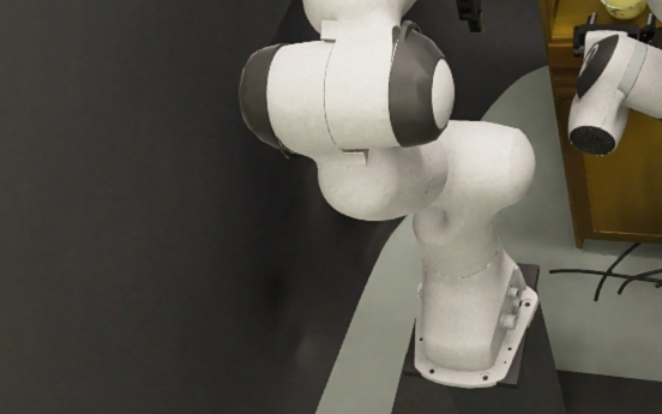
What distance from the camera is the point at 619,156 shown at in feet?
6.913

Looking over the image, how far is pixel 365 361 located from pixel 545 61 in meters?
0.959

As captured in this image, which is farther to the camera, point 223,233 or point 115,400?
point 223,233

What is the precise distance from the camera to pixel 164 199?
71.96 inches

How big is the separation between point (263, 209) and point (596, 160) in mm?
683

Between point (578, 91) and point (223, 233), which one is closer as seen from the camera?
point (578, 91)

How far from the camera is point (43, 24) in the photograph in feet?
4.836

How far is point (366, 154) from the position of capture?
1.073 metres

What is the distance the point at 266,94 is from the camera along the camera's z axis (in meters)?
1.038

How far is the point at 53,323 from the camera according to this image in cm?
154.9

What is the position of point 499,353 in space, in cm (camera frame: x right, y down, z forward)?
(24.5, 21.3, 153.7)

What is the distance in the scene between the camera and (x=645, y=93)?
1.552 meters

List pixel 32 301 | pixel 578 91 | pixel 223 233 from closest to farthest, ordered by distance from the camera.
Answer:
pixel 32 301, pixel 578 91, pixel 223 233

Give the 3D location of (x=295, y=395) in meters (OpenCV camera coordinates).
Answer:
(-0.078, 0.414, 2.316)

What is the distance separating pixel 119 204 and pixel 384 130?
31.11 inches

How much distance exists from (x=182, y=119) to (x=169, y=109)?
5.1 cm

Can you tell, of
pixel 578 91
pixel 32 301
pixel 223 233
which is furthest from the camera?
pixel 223 233

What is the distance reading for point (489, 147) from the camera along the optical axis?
4.215ft

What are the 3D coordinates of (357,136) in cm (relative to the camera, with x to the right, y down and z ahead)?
(2.6, -6.9, 102.1)

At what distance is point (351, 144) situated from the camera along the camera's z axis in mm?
1037

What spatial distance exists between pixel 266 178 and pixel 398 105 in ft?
3.986

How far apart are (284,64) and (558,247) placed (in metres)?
1.542
